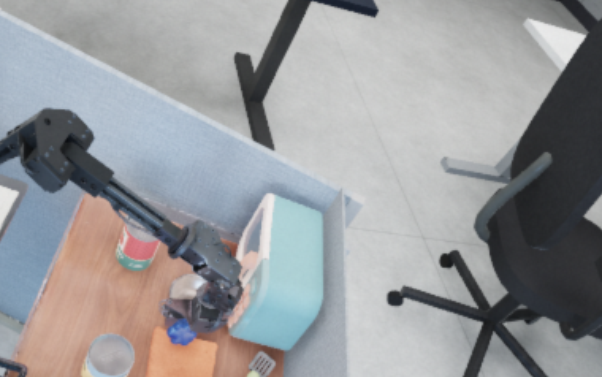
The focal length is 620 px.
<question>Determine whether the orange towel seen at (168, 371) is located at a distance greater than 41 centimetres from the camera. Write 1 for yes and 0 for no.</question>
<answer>1</answer>
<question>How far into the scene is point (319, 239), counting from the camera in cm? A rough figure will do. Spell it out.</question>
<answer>One hundred four centimetres.</answer>
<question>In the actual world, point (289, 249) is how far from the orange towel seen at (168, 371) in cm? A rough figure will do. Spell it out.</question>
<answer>Twenty-six centimetres.</answer>
